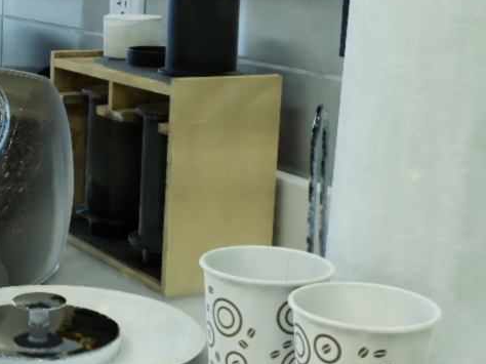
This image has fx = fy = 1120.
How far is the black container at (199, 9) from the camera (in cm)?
105.8
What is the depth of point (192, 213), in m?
1.016
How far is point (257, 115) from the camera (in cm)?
103.6
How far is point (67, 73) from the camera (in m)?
1.205
